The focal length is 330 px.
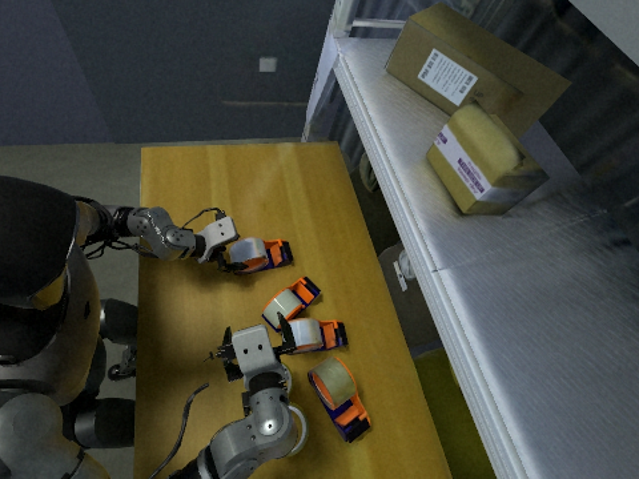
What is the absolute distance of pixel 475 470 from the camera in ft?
2.737

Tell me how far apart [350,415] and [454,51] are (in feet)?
2.660

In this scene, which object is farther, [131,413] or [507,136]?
[131,413]

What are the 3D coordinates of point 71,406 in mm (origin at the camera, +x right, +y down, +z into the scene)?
(-505, 340, 627)

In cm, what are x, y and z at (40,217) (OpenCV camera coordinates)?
(-23.6, -1.9, 25.9)

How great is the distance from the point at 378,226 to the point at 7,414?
1066mm

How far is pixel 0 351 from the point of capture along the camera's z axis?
330 millimetres

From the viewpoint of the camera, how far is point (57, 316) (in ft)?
1.248

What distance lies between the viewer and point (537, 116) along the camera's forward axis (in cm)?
72.9

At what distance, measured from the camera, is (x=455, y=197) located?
699 mm

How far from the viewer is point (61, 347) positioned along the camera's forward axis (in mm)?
376

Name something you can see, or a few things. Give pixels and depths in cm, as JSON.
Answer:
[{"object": "small brown carton", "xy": [495, 186], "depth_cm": 61.5}, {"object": "white roll", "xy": [237, 249], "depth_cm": 73.8}, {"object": "tan roll", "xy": [330, 369], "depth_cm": 65.4}]

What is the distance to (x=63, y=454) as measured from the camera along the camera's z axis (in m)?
0.336

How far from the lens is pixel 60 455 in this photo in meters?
0.333

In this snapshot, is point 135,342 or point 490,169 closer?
point 490,169

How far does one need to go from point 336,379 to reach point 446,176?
46.8 cm

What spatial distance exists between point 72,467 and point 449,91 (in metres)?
0.956

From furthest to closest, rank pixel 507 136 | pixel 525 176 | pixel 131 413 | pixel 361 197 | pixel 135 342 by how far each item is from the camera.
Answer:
pixel 361 197
pixel 135 342
pixel 131 413
pixel 507 136
pixel 525 176
